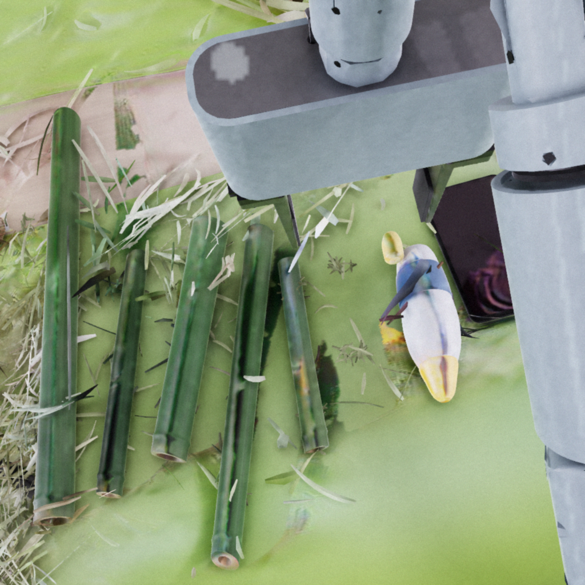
What depth would a depth sensor at the camera report for the long dark green bamboo tube located at (242, 448) (cm)? Return JSON.
Answer: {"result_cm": 52.2}
The spot at (61, 85) is further than the thin dark green bamboo tube located at (127, 310) by how much (cm)? Return JSON.
Answer: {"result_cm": 22.5}
Along the viewing direction, how far away is the spot at (286, 394) (cm)? Return JSON.
Answer: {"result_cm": 56.3}
Estimate the distance between the camera and the spot at (361, 328). Give it in cm. Return JSON.
Answer: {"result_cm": 58.6}
As seen in the photo, which lies farther from the camera: the spot at (504, 272) or the spot at (371, 504)? Return JSON.
Answer: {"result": "spot at (504, 272)"}
Which one's nearer, the spot at (184, 538) or the spot at (111, 332)? Return JSON.
Answer: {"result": "spot at (184, 538)"}
Q: distance between the long dark green bamboo tube located at (242, 448) and the spot at (184, 538) (cm)? Return JSON.
Answer: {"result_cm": 8.6}
how far between the thin dark green bamboo tube located at (127, 310) and the spot at (361, 328)
Give it in cm. Return JSON.
Answer: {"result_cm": 22.8}
